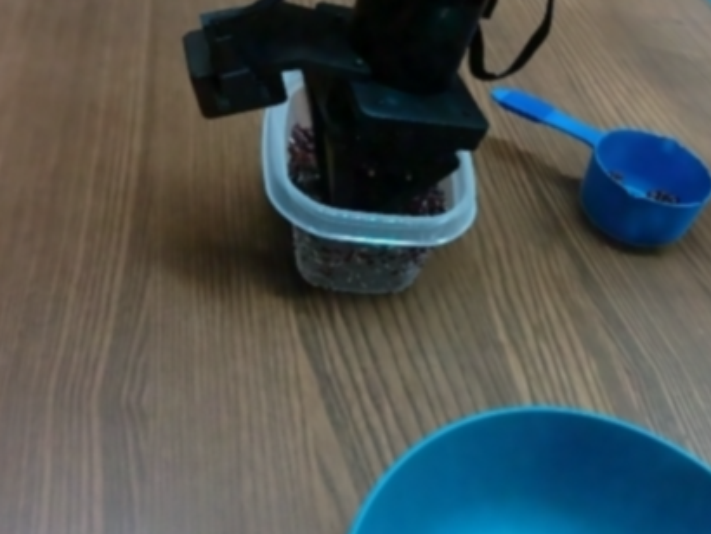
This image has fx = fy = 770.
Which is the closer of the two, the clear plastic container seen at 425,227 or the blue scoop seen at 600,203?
In this photo, of the clear plastic container seen at 425,227 and the blue scoop seen at 600,203, the one closer to the camera is the clear plastic container.
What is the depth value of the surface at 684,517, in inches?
The distance from the camera to the surface at 684,517 is 11.2 inches.
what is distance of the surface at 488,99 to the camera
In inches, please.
Along the camera's viewing axis, the surface at 488,99 is 25.5 inches out.
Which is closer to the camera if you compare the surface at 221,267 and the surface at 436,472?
Depth-wise, of the surface at 221,267 and the surface at 436,472, the nearer is the surface at 436,472.
